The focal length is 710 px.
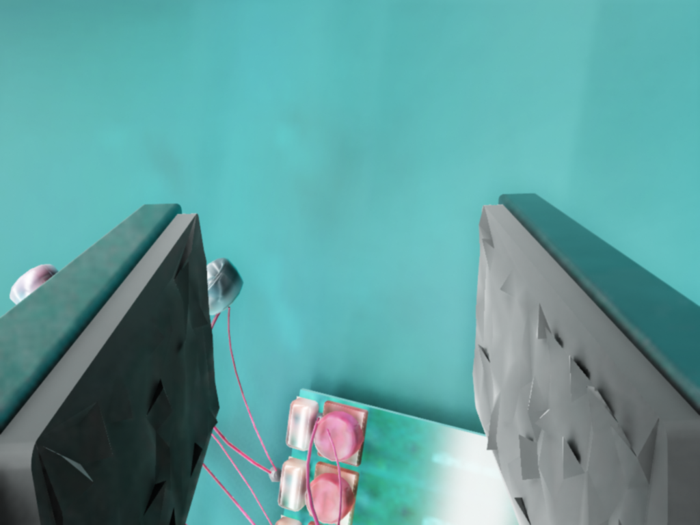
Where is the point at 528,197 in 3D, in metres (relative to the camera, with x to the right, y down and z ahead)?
(0.018, -0.007, 0.072)

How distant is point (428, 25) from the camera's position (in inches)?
4.58

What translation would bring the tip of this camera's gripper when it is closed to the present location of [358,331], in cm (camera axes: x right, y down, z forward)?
(0.2, 0.7, 4.7)

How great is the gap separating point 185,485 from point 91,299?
0.071 ft

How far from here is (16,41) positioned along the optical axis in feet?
0.489

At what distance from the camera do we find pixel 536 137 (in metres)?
0.111

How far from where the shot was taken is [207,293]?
0.074m

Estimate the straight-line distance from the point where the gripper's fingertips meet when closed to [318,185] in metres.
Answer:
0.052

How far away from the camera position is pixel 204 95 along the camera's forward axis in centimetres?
13.3

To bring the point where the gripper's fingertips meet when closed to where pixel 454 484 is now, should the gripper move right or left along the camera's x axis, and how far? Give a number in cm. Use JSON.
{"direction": "right", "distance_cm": 1.8}

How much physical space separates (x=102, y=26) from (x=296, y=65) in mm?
44

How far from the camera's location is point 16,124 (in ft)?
0.494

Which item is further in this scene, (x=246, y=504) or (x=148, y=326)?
(x=246, y=504)

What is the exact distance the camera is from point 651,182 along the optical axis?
10.5cm

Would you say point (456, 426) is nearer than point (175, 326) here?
No

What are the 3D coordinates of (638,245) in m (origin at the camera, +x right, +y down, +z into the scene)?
(0.043, -0.003, 0.107)

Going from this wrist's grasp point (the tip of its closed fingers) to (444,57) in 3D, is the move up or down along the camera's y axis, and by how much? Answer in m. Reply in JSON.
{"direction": "up", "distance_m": 0.039}

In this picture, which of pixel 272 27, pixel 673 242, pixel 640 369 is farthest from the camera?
pixel 272 27

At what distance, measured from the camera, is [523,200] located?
71 millimetres

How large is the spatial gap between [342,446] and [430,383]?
0.018 metres

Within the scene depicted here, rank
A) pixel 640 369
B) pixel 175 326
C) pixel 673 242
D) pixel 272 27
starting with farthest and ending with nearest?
1. pixel 272 27
2. pixel 673 242
3. pixel 175 326
4. pixel 640 369

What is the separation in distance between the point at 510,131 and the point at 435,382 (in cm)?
4.3

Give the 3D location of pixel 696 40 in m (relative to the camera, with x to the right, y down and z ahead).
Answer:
(0.050, -0.032, 0.102)

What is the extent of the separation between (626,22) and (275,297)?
0.074 meters

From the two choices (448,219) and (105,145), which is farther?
(105,145)

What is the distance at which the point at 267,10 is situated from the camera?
127 millimetres

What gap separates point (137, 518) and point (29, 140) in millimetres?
124
